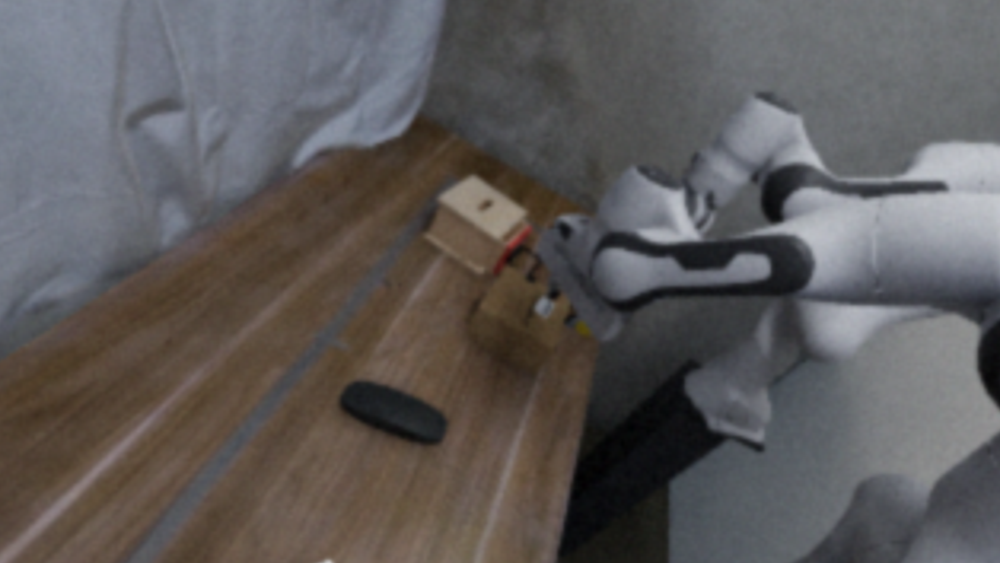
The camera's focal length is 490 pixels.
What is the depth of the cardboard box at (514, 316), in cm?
89.2
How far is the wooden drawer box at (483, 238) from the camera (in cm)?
109.2
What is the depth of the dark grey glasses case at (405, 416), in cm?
71.5
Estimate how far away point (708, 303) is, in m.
1.61
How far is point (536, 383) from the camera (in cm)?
94.4
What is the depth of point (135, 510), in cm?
54.7
